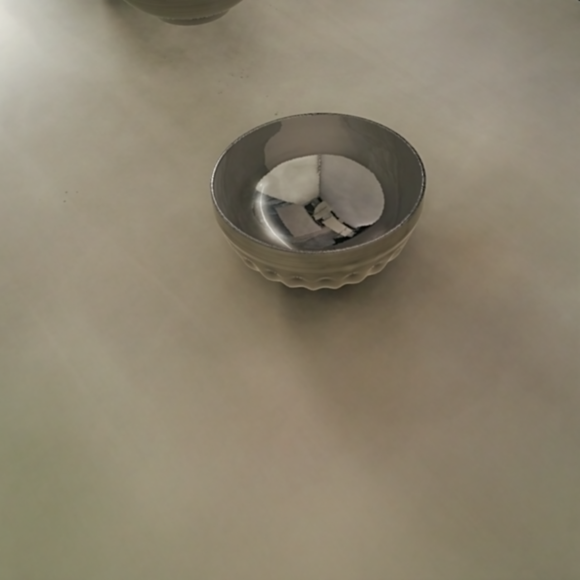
<question>I'm trying to figure out if the spot at column 19, row 255 or the spot at column 573, row 515 is closer to the camera. Which?
a. the spot at column 19, row 255
b. the spot at column 573, row 515</question>
<answer>b. the spot at column 573, row 515</answer>
<question>Guess how far the spot at column 391, row 78 is from the lens.
a. 39.8 inches
b. 27.0 inches</question>
<answer>b. 27.0 inches</answer>
<question>Measure the spot at column 391, row 78 to the spot at column 491, row 307, straight line.
a. 2.7 inches
b. 5.3 inches
c. 10.7 inches</question>
<answer>c. 10.7 inches</answer>
<question>Judging by depth only, is the spot at column 83, row 132 nearer to the viewer than the spot at column 491, row 307?
a. No
b. Yes</question>
<answer>a. No</answer>
<question>Depth of the spot at column 398, row 431 from the viewer?
a. 9.1 inches
b. 17.6 inches</question>
<answer>b. 17.6 inches</answer>
<question>How far is the spot at column 458, row 396 to the spot at column 83, row 132?
a. 8.2 inches
b. 15.2 inches</question>
<answer>b. 15.2 inches</answer>
<question>How distant is the spot at column 573, row 515 from the spot at column 19, row 255?
a. 15.8 inches
b. 33.3 inches</question>
<answer>a. 15.8 inches</answer>
